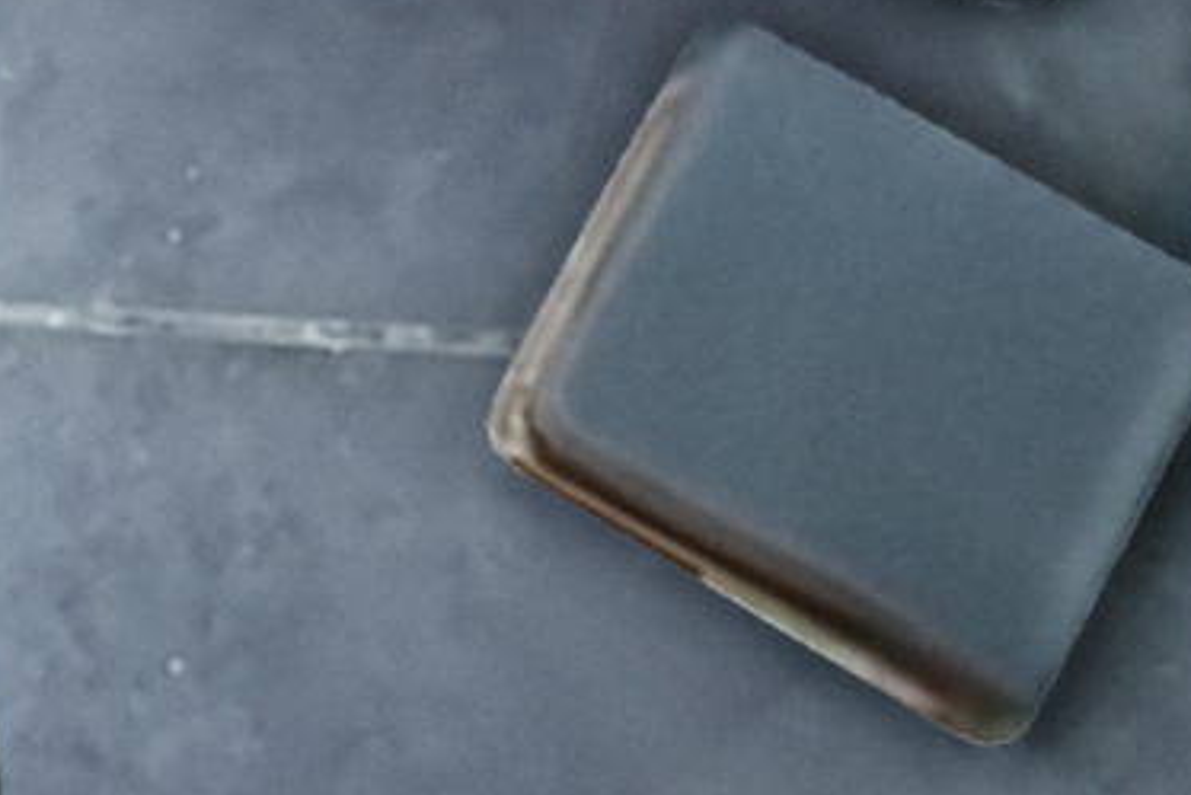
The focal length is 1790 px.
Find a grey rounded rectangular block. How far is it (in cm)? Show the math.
Location: (943, 499)
Edges: (582, 229), (1132, 531)
Size in pixels = √((1132 − 582)² + (531 − 229)²) = 627 px
Actual size ≈ 10.5 cm
Distance = focal length × actual size / size in pixels = 1790 × 10.5 / 627 = 30.0 cm
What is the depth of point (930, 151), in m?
0.313
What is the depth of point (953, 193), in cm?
31.1
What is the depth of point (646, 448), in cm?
30.5
